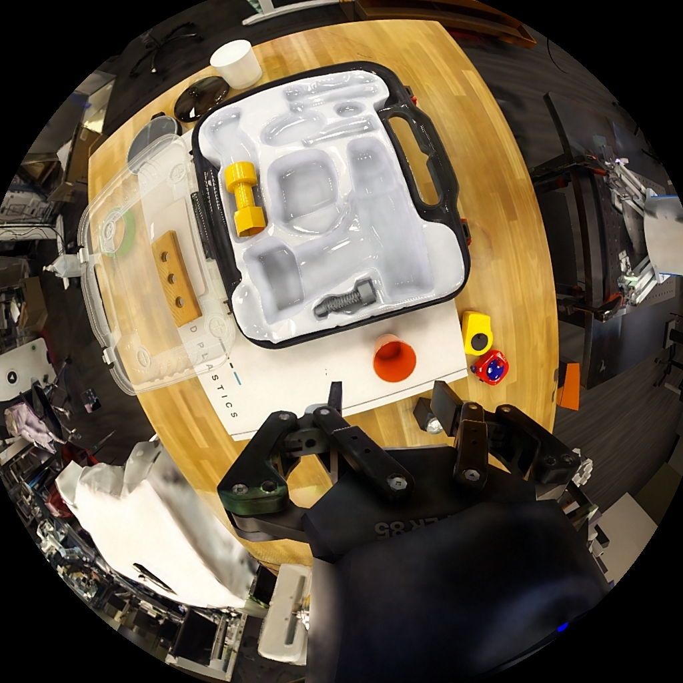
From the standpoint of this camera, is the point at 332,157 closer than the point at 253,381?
Yes

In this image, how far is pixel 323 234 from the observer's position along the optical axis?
7.98 inches

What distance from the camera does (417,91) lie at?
27.0 centimetres

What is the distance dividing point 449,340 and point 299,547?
0.706 metres

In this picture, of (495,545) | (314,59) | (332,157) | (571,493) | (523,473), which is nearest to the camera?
(495,545)

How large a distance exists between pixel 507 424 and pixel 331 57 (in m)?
0.593

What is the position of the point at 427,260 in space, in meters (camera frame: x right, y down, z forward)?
(0.072, -0.068, 0.196)

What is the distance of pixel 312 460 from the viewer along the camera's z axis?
455 millimetres

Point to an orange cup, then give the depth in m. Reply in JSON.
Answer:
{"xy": [398, 368], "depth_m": 0.252}

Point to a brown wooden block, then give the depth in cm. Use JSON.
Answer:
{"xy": [167, 245], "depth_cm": 23.3}

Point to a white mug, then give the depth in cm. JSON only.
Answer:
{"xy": [235, 77], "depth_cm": 23.4}

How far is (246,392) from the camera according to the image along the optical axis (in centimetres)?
29.5

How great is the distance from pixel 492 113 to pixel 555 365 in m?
0.514

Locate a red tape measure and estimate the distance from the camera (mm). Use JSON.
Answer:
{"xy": [487, 365], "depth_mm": 368}

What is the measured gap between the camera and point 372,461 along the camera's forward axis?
0.257 ft

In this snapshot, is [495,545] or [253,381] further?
[253,381]

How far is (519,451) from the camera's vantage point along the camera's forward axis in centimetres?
9.3

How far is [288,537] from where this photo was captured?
0.064 meters

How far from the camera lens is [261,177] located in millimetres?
187

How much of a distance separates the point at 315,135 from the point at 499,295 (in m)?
0.360

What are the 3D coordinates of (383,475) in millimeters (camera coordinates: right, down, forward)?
(13, 42, 71)

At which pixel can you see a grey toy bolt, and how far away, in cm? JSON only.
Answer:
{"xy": [365, 296], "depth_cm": 20.4}
